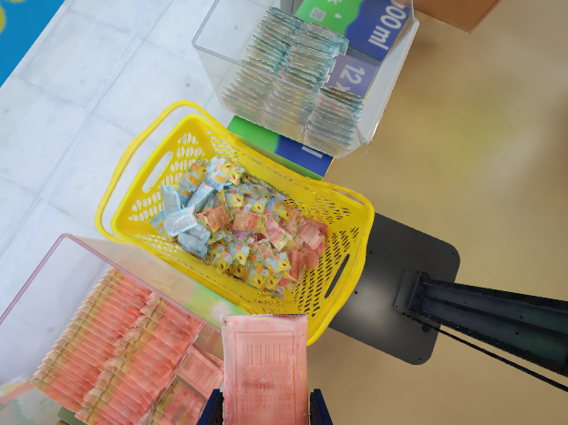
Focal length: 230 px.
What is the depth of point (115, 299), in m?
0.358
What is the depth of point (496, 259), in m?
1.332
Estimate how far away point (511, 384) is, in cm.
123.8
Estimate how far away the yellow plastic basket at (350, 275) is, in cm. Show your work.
Actual span ≈ 49.3 cm
Opposite edges: (121, 155), (357, 282)
Span in pixels = √((357 - 121)² + (282 - 155)²) = 268 px
Depth = focal length × actual span / span in pixels = 230 × 49.3 / 268 = 42.3 cm
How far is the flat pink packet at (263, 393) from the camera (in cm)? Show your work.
Actual span ≈ 4.6 cm
Opposite edges: (224, 394), (308, 393)
Span in pixels = √((308 - 224)² + (394 - 393)²) = 84 px
Depth = focal length × actual span / span in pixels = 230 × 4.6 / 84 = 12.6 cm
